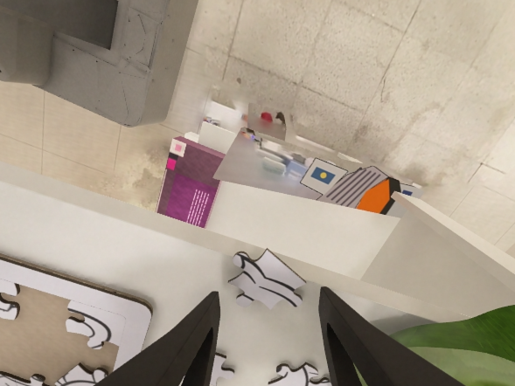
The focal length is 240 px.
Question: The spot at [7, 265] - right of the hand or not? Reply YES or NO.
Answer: NO

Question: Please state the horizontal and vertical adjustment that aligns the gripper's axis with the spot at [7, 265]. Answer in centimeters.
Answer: left by 12.1 cm, then up by 1.4 cm

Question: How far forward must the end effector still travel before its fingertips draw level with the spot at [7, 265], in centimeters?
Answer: 0.8 cm

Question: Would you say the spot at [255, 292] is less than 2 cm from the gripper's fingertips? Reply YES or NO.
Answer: YES

